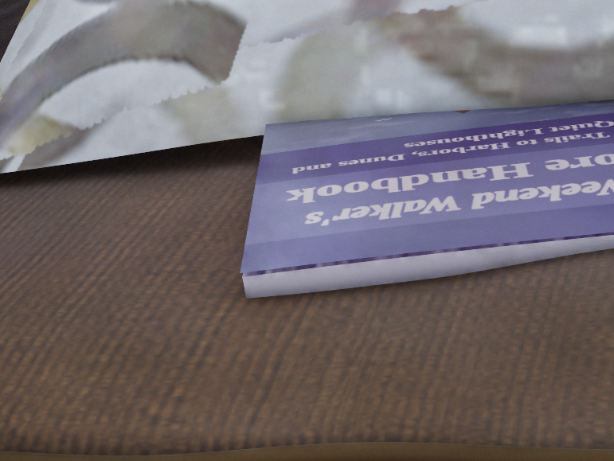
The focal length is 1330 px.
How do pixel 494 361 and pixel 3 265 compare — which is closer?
pixel 494 361

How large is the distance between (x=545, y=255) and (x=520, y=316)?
0.097ft

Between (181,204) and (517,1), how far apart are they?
0.418ft

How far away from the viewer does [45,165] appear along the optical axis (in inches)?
18.21

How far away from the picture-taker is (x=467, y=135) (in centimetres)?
41.3

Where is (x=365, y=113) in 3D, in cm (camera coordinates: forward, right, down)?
(44.0, 2.0, -3.9)

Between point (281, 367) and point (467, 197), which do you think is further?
point (467, 197)

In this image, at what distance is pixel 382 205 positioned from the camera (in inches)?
14.80

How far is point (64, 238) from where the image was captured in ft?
1.354

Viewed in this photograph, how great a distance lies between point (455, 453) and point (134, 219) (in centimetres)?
16.8

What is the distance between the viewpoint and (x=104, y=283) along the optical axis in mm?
378

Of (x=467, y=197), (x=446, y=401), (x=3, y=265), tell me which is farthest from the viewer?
(x=3, y=265)

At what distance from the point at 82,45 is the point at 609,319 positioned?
0.245 metres

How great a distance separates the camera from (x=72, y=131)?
1.528 ft

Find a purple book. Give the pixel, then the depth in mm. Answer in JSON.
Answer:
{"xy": [514, 167], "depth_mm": 387}

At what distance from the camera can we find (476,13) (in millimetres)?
435

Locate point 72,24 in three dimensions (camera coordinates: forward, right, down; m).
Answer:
(0.493, -0.088, -0.077)

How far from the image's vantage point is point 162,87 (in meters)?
0.462
